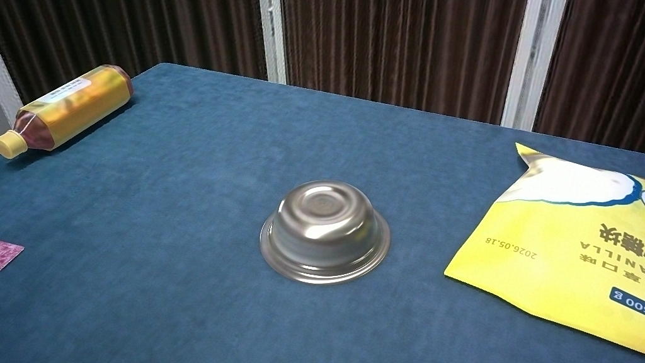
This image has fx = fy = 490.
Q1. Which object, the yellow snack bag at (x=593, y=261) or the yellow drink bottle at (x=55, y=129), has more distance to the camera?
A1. yellow drink bottle

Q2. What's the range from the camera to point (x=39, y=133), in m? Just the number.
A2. 0.633

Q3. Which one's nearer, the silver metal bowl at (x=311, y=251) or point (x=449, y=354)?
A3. point (x=449, y=354)

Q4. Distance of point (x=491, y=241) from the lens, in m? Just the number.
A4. 0.474

